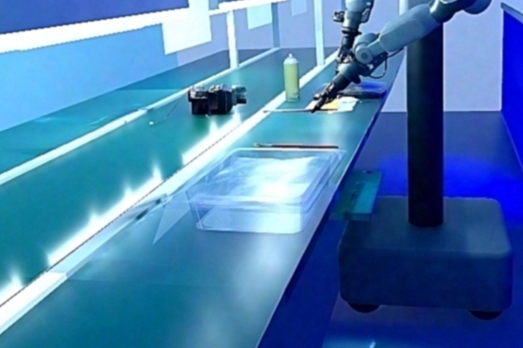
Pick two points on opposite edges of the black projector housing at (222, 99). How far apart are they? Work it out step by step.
Actual size ≈ 22.8 cm
Edge pixels: (188, 99), (246, 99)
Size in the image = 246 - 188 = 58 px
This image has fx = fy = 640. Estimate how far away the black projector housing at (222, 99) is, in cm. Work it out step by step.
Depth = focal length * actual size / size in the image = 640 * 22.8 / 58 = 251.6 cm
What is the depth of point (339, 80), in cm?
201.9
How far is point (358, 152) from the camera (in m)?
1.935
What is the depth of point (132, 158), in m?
1.941
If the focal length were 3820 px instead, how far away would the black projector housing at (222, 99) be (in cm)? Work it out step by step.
Depth = focal length * actual size / size in the image = 3820 * 22.8 / 58 = 1501.7 cm
